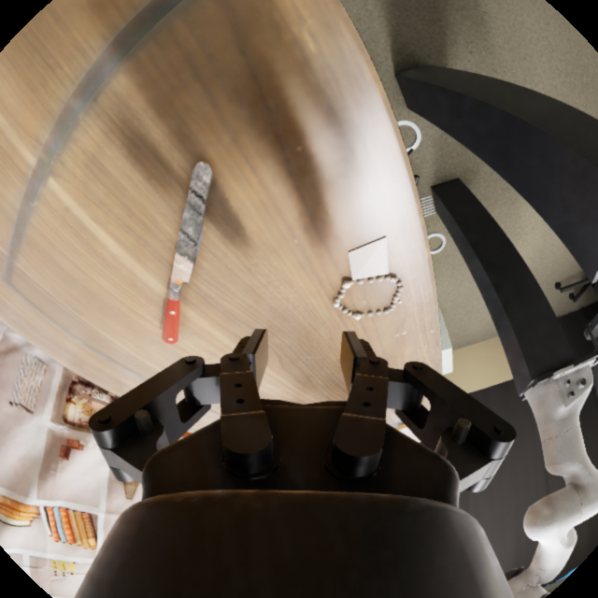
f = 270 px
Q: Please tell me the depth of the red handled utensil located at (192,207) as seen from the camera. In centimetres, please. Number only.
A: 15.3
Q: Estimate the true distance between the red handled utensil located at (192,207) and the point at (333,346). In centimetres, please. Number only.
A: 20.0
Q: How far would I have to move to get from the point at (28,222) to the point at (22,338) in a straight line in centimetres? Number only.
A: 47.1
Q: Let me check the distance from the point at (151,185) to the point at (122,497). In centimetres, please. Number only.
A: 76.3
Q: Which lies at a shorter distance from the camera: the point at (22,338) or the point at (333,346)?
A: point at (333,346)
Q: Which one's further back, the point at (482,124) or the point at (434,376)?
A: point at (482,124)
Q: Please determine how far apart the point at (482,124) and the point at (434,376) are. In centimetres, please. Number only.
A: 49.9
Q: Need depth of the point at (28,222) from the camera. In centimetres, please. Number only.
A: 15.1
